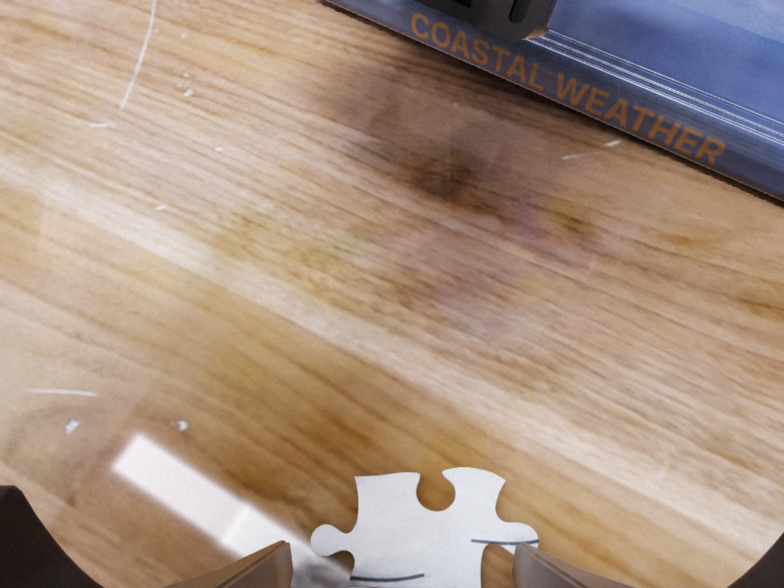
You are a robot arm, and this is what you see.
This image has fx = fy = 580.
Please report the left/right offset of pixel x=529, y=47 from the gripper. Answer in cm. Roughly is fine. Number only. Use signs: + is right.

5

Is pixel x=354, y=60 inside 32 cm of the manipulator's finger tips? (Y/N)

Y

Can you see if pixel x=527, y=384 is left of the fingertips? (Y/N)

N

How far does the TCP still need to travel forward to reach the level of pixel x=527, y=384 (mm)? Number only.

42

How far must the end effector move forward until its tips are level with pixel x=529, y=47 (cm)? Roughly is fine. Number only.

13

